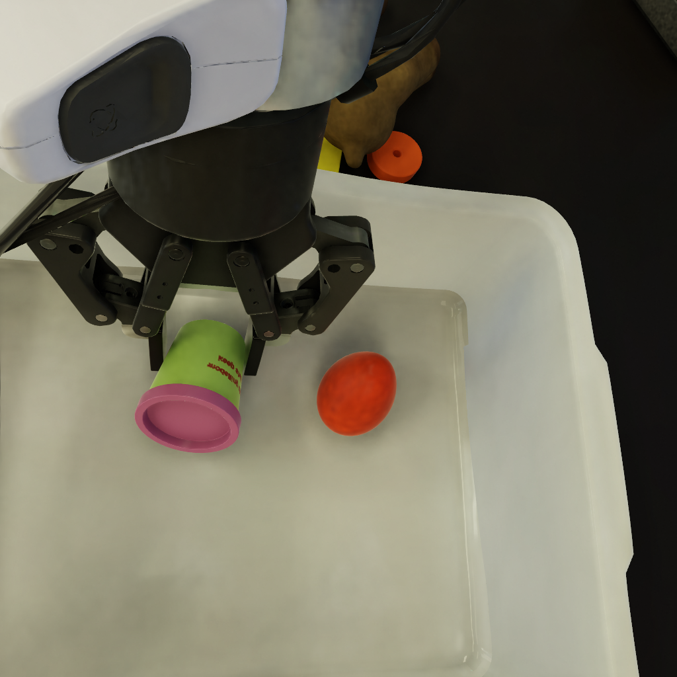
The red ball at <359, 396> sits 306 mm from the camera.
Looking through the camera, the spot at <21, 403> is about 314 mm away.
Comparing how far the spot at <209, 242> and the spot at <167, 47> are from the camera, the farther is the spot at <209, 242>.
